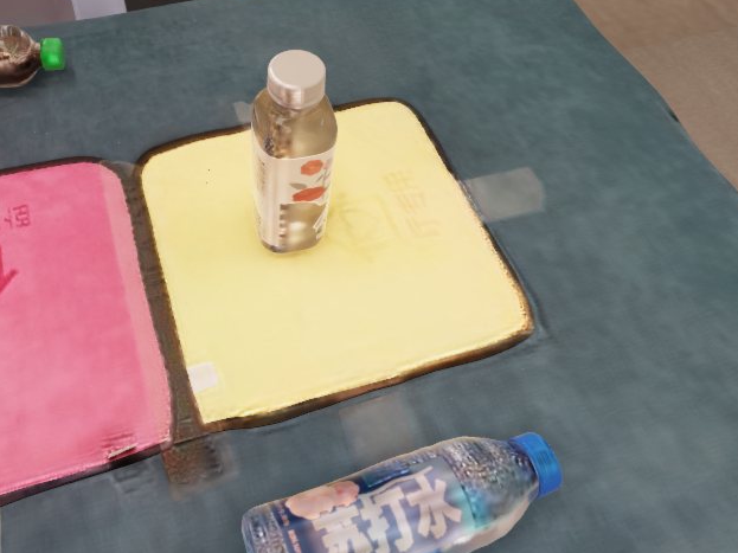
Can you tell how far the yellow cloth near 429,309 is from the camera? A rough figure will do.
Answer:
0.56 metres
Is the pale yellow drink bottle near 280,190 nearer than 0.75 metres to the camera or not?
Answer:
Yep
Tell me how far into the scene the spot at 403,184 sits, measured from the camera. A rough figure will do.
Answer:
0.63 metres
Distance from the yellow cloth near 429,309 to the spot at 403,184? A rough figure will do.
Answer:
0.13 metres
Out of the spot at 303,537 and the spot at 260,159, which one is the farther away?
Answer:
The spot at 260,159
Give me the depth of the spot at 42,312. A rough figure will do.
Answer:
0.51 metres
